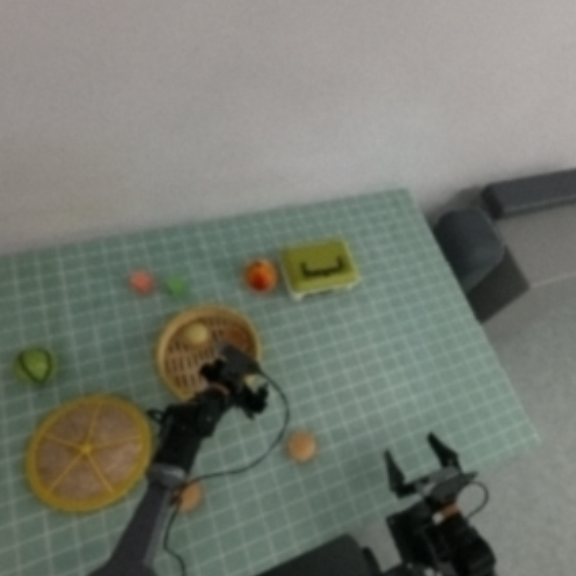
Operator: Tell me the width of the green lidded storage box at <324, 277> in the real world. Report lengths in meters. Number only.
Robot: 0.180
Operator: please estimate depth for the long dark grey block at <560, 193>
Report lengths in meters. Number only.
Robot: 1.406
